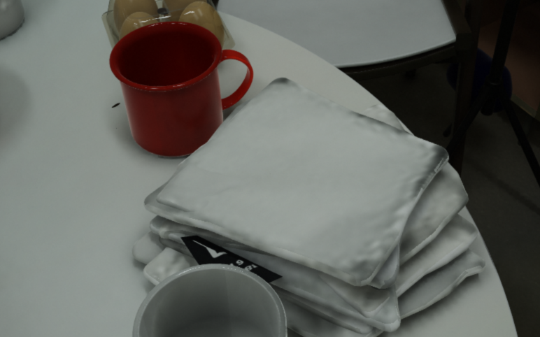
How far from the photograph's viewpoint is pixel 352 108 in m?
0.66

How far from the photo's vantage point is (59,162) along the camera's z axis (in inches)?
24.38

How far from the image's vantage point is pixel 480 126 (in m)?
1.68

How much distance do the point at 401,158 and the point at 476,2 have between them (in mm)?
827

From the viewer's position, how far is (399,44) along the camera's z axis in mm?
1225

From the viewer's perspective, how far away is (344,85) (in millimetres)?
678

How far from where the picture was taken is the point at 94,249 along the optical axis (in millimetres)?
551

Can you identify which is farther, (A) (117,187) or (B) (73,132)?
(B) (73,132)

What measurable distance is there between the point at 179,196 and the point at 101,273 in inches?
3.50

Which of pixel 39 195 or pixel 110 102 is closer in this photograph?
pixel 39 195

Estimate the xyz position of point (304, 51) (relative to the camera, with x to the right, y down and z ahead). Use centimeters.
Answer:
(3.4, -11.4, 71.8)

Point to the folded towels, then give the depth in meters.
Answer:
(301, 186), 0.489 meters

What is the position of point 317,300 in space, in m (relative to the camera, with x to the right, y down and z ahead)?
(0.030, 0.086, 0.474)

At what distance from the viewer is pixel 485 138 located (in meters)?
1.66

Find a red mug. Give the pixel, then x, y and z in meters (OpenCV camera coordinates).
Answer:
[172, 70], at (-0.087, -0.087, 0.649)

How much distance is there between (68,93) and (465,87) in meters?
0.85

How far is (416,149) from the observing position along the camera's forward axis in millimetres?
504

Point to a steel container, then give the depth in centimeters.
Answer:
(1, 0), 72.6 centimeters

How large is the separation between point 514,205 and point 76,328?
1.19m

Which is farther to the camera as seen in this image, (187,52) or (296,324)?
(187,52)
